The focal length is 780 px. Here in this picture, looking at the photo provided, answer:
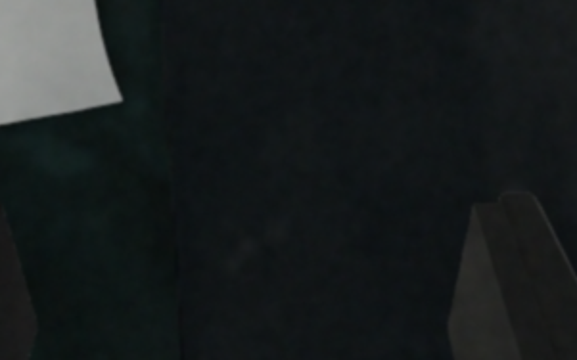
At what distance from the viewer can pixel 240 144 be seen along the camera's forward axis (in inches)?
6.55

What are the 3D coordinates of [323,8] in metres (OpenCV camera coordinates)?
(0.007, -0.035, 0.161)

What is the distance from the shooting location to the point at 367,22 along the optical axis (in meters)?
0.161

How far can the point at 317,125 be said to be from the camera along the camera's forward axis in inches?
6.53

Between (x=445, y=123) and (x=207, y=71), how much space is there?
2.02 inches

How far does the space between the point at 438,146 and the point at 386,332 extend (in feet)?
0.144

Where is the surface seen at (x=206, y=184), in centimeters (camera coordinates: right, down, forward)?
(-1.8, 0.1, 16.8)

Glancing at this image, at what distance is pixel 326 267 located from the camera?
173mm

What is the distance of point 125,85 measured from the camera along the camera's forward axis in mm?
222

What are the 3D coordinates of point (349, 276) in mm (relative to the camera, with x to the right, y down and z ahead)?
(14, 22, 173)

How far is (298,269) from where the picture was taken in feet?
0.566

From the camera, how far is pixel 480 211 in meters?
0.089

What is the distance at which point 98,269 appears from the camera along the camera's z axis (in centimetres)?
23.3

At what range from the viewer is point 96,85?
0.220m
